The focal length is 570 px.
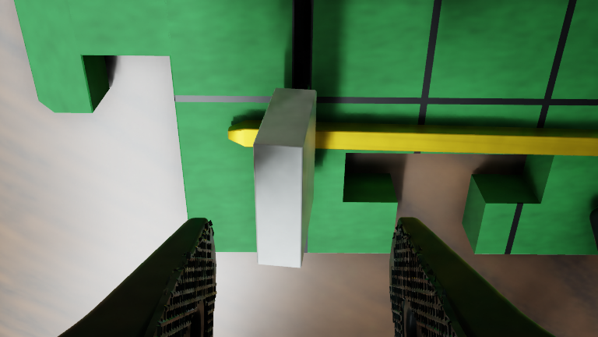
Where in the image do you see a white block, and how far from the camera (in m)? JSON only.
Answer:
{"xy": [283, 221], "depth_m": 0.108}

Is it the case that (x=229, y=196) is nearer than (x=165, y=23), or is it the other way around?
(x=165, y=23)

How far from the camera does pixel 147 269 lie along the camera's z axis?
0.071 m

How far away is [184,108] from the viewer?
0.430 feet

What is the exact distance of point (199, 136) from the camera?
13.5cm

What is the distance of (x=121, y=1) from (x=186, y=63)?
1.8 cm

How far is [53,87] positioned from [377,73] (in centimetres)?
7.3

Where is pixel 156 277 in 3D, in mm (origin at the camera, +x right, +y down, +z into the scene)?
(-17, 13, 69)

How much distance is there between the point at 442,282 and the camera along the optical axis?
0.221ft

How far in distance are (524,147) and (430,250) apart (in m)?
0.066

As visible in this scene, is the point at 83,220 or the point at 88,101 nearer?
the point at 88,101

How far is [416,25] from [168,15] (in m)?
0.052

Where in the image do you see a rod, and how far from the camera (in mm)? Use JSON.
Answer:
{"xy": [420, 143], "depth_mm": 130}

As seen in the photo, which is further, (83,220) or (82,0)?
(83,220)

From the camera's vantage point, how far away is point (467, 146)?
0.429 feet

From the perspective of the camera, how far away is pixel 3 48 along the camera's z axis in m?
0.139

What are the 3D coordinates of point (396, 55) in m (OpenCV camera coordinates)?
(0.021, -0.025, 0.125)

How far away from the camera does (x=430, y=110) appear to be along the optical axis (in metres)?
0.132

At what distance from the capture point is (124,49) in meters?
0.124
